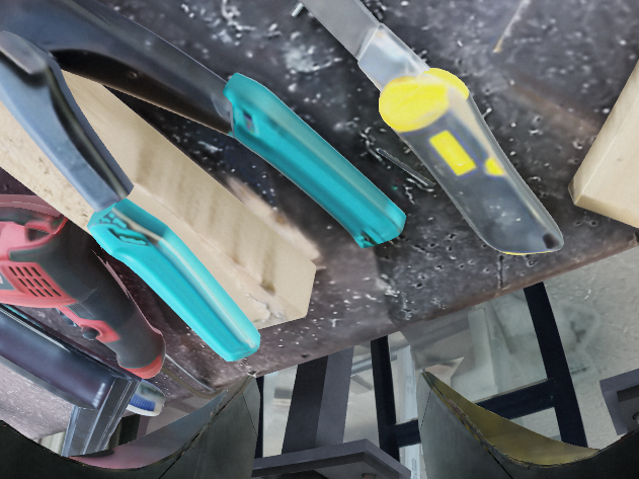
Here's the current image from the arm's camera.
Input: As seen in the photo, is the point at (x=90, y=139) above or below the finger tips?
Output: The point at (x=90, y=139) appears above the finger tips in the photo.
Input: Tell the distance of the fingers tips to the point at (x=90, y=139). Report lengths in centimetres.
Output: Distance is 15.5 cm.
